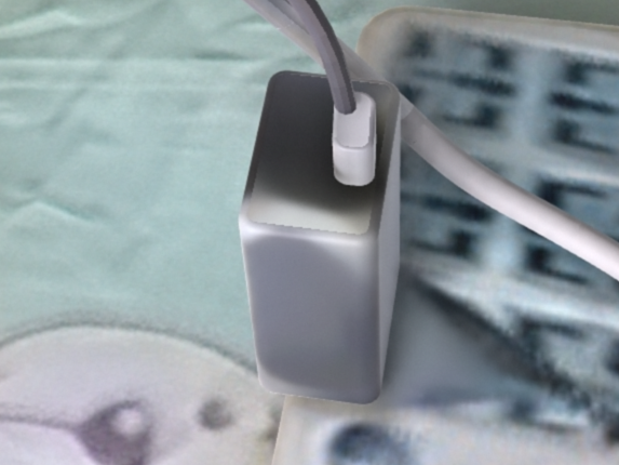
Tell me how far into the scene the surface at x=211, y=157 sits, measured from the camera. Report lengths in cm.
46.7 centimeters

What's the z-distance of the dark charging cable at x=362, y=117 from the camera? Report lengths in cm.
31.6 centimeters

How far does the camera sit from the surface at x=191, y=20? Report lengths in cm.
49.6 centimeters

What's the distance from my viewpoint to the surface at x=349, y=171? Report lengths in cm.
32.1 centimeters

